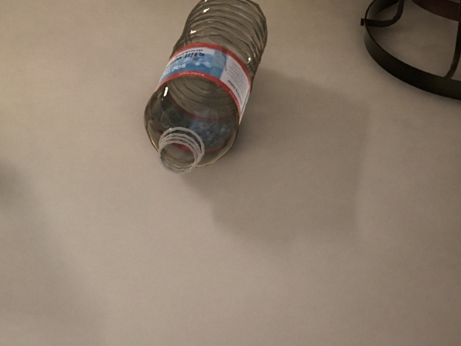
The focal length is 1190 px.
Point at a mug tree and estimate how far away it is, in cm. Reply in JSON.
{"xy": [449, 90], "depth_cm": 89.6}
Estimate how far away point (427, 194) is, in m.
0.794
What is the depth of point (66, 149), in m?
0.840
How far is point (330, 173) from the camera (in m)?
0.815
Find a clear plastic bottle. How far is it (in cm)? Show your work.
Location: (198, 80)
Edge pixels: (166, 65), (246, 103)
Size in the image = √((246 - 166)² + (103 - 65)²) = 89 px
Real size ≈ 6.1 cm
Distance from the camera = focal length × real size / size in the image = 1190 × 6.1 / 89 = 81.6 cm
